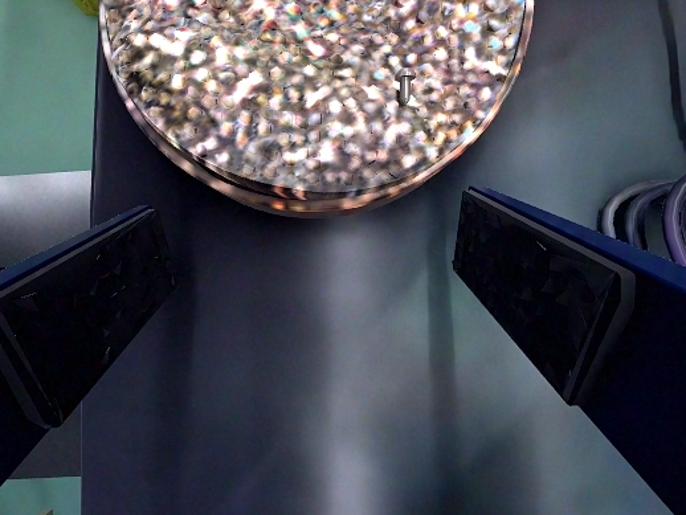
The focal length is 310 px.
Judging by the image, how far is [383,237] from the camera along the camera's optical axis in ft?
0.380

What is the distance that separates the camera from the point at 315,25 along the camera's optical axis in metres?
0.096

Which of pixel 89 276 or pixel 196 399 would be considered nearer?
pixel 89 276

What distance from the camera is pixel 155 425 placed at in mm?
110

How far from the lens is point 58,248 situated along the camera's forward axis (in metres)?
0.057

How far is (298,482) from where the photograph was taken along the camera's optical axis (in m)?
0.113

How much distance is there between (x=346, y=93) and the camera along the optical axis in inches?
3.41

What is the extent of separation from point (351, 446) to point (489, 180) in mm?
111

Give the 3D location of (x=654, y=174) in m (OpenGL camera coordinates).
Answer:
(0.114, 0.031, -0.121)

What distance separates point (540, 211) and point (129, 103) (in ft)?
0.383

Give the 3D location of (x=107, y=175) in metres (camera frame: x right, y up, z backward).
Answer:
(-0.091, 0.032, -0.111)

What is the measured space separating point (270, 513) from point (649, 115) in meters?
0.202

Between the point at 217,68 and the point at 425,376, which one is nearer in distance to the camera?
the point at 217,68

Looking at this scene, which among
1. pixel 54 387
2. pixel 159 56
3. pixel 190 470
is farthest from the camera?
pixel 190 470

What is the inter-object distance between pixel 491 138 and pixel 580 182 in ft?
0.119

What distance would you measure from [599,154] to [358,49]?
97 millimetres

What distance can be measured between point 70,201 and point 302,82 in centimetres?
61.9

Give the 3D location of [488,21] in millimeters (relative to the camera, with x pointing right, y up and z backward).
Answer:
(45, 74, -99)

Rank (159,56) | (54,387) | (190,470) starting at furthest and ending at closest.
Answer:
(190,470) → (159,56) → (54,387)

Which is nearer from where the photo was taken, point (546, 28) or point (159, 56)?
point (159, 56)

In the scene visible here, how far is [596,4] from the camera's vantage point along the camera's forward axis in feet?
0.400

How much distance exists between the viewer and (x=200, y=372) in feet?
0.366

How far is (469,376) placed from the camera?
0.116m
